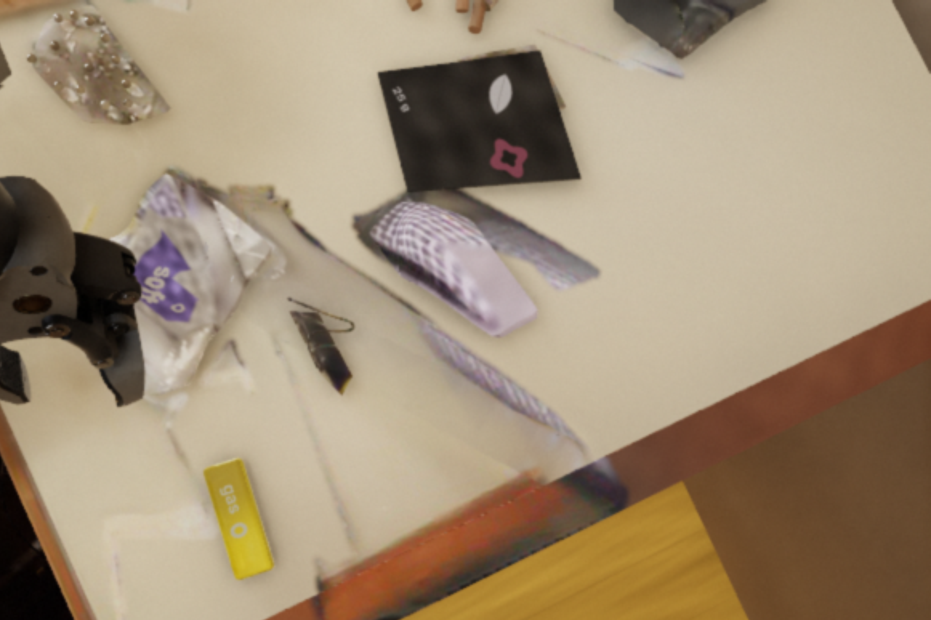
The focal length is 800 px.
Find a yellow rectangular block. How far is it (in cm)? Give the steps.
Pixel: (245, 526)
Endpoints: (221, 463), (256, 574)
Size in pixels = √((256 - 221)² + (574 - 463)²) = 116 px
Actual size ≈ 6.1 cm
Distance from the camera = focal length · actual size / size in pixels = 800 · 6.1 / 116 = 42.1 cm
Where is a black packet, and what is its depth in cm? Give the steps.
Pixel: (515, 120)
Endpoints: (392, 137), (560, 114)
Size in pixels = √((560 - 392)² + (137 - 114)²) = 170 px
Actual size ≈ 9.8 cm
Distance from the camera = focal length · actual size / size in pixels = 800 · 9.8 / 170 = 46.1 cm
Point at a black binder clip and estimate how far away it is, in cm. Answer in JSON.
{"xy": [338, 374], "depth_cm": 43.6}
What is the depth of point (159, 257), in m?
0.43
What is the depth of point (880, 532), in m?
0.81
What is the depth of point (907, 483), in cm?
73.8
